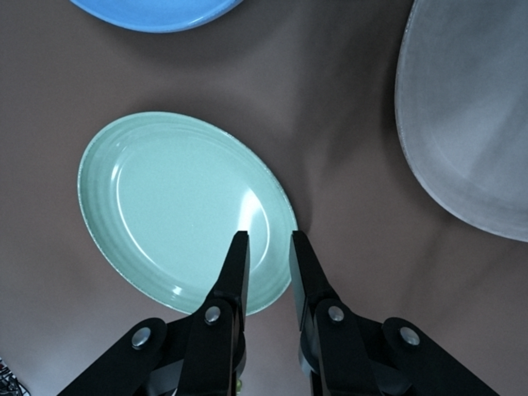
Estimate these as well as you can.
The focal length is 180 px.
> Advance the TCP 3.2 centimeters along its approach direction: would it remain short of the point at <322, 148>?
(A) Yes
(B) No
A
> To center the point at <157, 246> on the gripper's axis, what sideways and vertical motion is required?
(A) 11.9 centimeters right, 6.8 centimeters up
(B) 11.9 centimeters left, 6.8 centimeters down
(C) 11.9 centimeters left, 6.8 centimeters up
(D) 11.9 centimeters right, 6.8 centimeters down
B
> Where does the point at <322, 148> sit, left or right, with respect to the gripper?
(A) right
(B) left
A
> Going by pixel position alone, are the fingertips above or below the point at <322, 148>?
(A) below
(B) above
A
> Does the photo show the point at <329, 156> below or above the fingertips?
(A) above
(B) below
A
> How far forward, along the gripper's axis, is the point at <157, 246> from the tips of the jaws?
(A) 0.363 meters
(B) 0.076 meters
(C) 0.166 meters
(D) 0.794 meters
B
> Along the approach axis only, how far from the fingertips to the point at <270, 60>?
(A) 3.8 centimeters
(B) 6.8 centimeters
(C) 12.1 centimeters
B
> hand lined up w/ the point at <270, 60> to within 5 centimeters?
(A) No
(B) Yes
A
